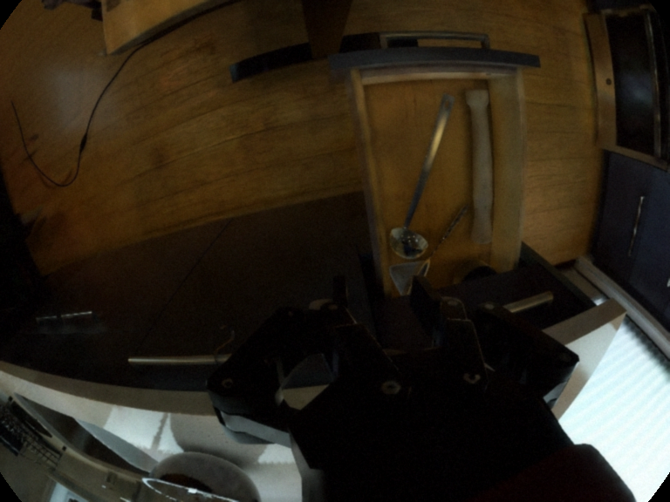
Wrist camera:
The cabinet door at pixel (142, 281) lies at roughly 0.637 meters from the camera.
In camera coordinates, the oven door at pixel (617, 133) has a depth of 0.745 meters.
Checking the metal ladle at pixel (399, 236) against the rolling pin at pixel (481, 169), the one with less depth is the rolling pin.
